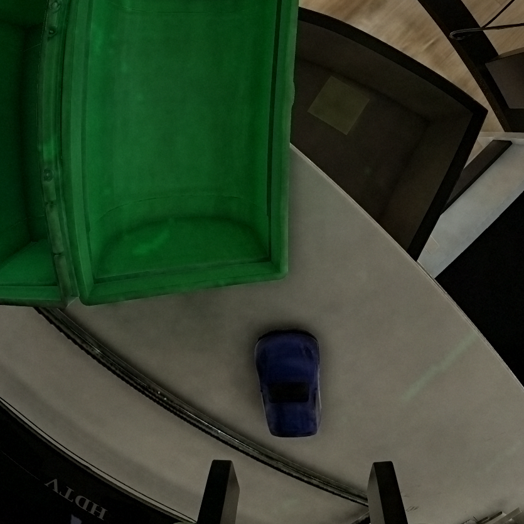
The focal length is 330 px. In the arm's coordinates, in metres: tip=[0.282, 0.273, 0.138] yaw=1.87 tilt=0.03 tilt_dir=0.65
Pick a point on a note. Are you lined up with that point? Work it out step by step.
Note: at (334, 107)
Spot straight below the gripper: (303, 376)
Gap right in the picture ≈ 0.032 m
Gap up in the picture ≈ 0.147 m
Picture right, in the arm's axes = (cos(yaw), sin(yaw)) = (cos(1.87), sin(1.87)) = (-0.295, 0.956)
Picture up, in the arm's axes = (-sin(yaw), cos(yaw)) = (-0.956, -0.295)
Move = gap right · picture right + gap up · picture up = 0.032 · (-0.295, 0.956) + 0.147 · (-0.956, -0.295) = (-0.150, -0.013) m
New position = tip + move = (0.282, 0.273) + (-0.150, -0.013) = (0.132, 0.260) m
Length of the move = √((-0.150)² + (-0.013)²) = 0.151 m
Lined up (within 0.02 m)? 0.151 ≥ 0.02, so no
